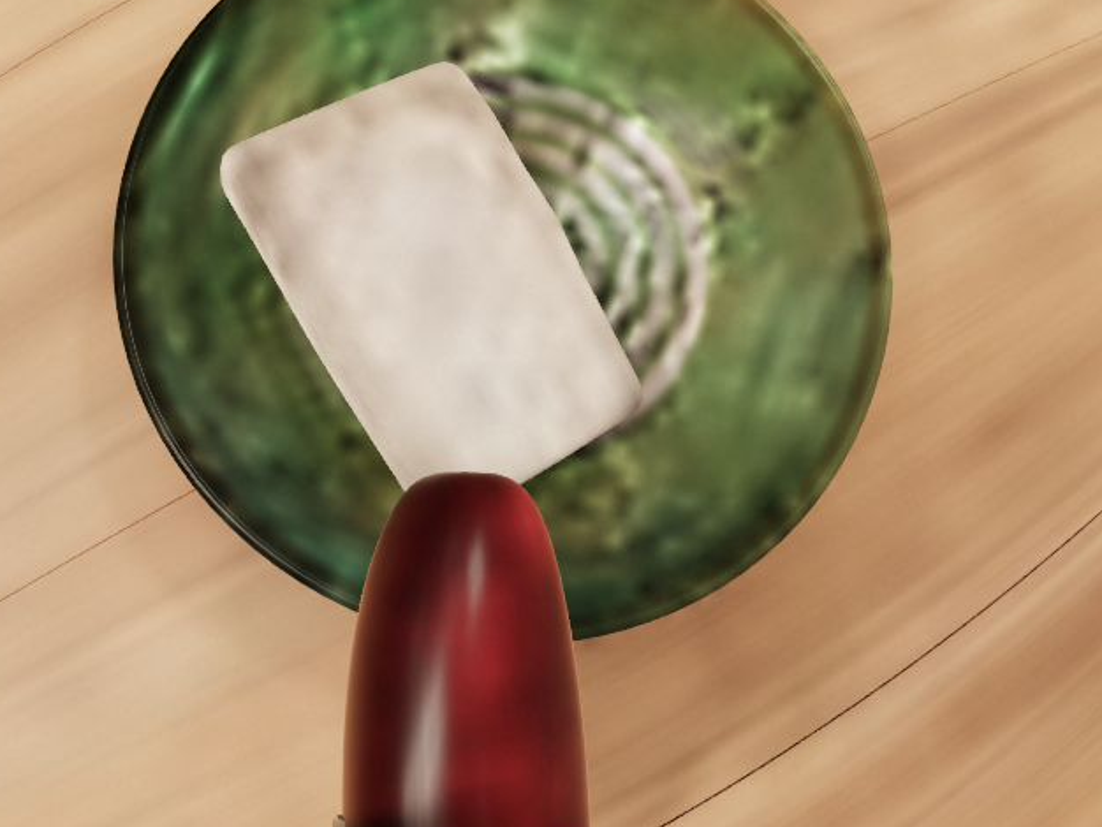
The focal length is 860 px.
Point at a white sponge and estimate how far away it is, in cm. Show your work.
Pixel: (470, 359)
Endpoints: (332, 103), (543, 471)
Span in the image = √((543 - 332)² + (471 - 103)²) = 424 px
Actual span ≈ 10.6 cm
Depth = focal length · actual span / span in the image = 860 · 10.6 / 424 = 21.5 cm
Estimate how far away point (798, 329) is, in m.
0.227
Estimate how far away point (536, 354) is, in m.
0.207
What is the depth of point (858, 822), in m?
0.248
